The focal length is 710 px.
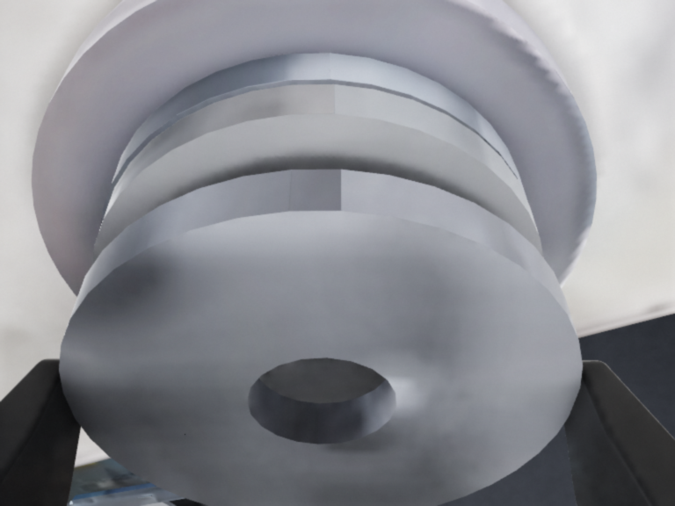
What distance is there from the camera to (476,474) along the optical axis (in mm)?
119

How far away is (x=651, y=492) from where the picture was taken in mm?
84

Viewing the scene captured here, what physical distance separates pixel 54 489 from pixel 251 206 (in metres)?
0.05

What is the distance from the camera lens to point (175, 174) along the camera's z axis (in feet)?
0.33

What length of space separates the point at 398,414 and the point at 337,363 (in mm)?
26

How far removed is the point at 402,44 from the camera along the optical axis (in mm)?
104

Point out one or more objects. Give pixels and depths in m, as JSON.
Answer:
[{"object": "grey metal ring", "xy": [402, 309], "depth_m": 0.090}]

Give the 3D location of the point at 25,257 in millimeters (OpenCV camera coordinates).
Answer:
(-64, 1, 147)

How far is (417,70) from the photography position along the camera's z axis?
0.351ft

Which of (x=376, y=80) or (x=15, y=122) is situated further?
(x=15, y=122)

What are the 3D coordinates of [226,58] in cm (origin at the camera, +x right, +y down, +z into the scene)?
(-1.6, -2.9, 10.5)

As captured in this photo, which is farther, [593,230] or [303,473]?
[593,230]

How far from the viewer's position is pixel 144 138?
0.349 feet

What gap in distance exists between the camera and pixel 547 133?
115 millimetres

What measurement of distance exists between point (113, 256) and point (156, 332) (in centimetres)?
1.2

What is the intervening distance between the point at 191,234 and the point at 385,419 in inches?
1.79

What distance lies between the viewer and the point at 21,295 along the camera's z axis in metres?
0.15

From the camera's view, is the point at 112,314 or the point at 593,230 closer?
the point at 112,314
